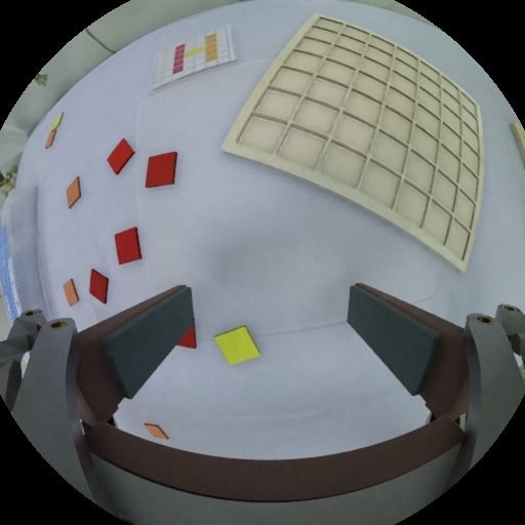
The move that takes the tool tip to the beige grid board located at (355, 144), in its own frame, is 5.9 cm right, 10.0 cm up and 1.9 cm forward.
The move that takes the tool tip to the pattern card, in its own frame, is 5.9 cm left, 21.5 cm up and 2.8 cm forward.
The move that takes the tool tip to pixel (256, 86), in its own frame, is 0.9 cm left, 15.0 cm up and 2.2 cm forward.
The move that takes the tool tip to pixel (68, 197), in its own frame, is 21.8 cm left, 8.7 cm up and 3.7 cm forward.
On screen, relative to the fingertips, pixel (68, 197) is higher.
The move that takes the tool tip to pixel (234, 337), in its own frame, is 2.5 cm left, 3.7 cm down and 2.3 cm forward.
